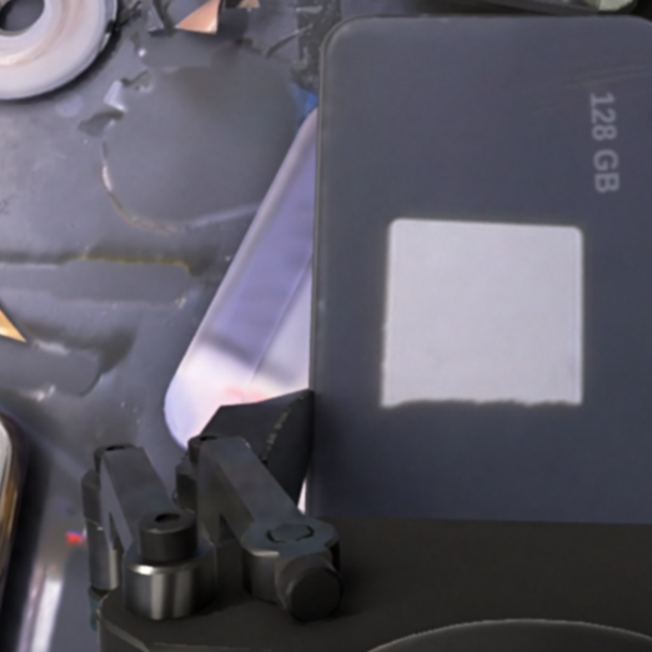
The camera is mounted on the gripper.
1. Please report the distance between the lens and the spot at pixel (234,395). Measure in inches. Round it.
Looks like 11 in.
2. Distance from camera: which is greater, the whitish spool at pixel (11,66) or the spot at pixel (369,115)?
The whitish spool at pixel (11,66) sits farther back.
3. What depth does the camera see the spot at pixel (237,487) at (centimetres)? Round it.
About 15 cm.
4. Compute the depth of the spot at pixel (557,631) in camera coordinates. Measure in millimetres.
I'd estimate 97 mm.
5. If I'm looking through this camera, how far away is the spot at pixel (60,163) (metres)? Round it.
The depth is 0.32 m.
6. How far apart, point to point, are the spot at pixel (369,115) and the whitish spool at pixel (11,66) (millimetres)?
About 128 mm, straight-line.
